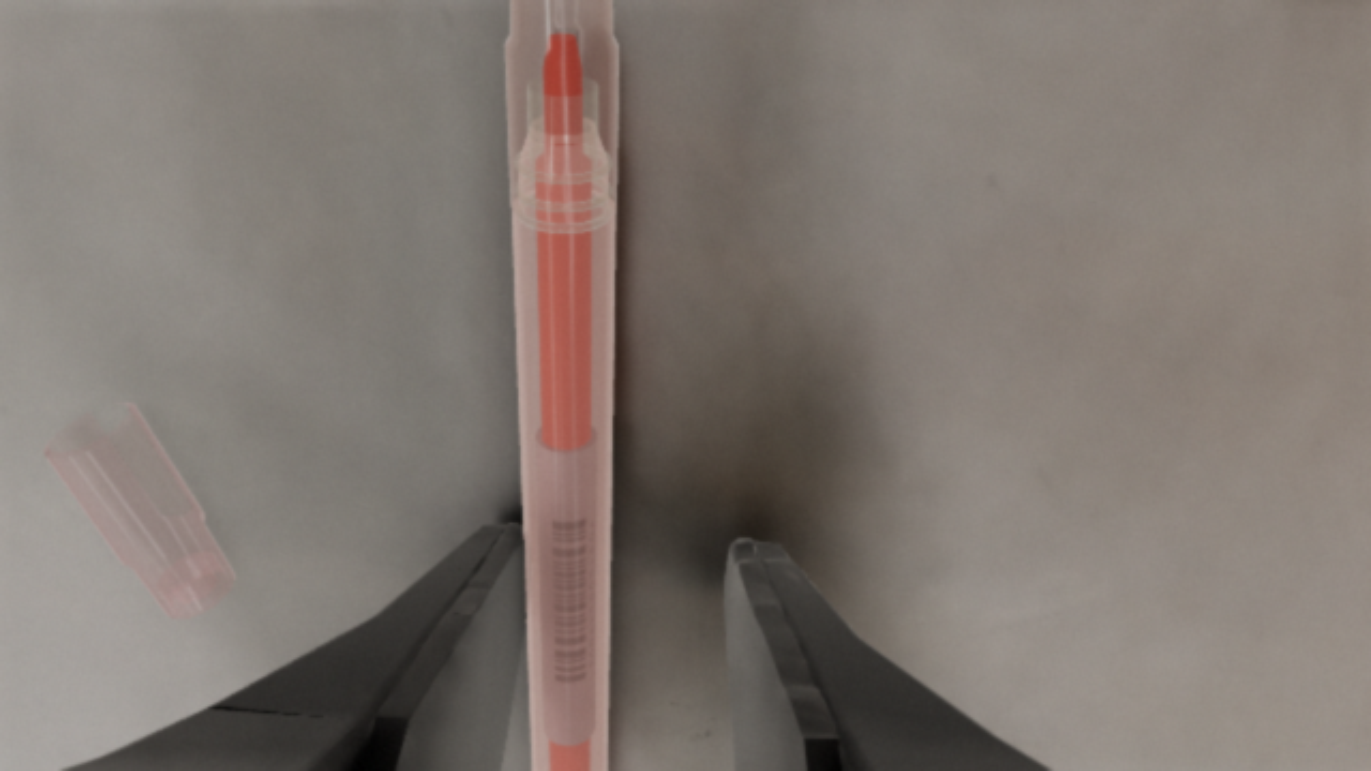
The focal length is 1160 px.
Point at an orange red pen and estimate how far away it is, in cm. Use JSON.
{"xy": [573, 667], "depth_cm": 14.8}
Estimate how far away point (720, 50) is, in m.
0.118
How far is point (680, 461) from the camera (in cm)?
14.4
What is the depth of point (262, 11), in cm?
11.5
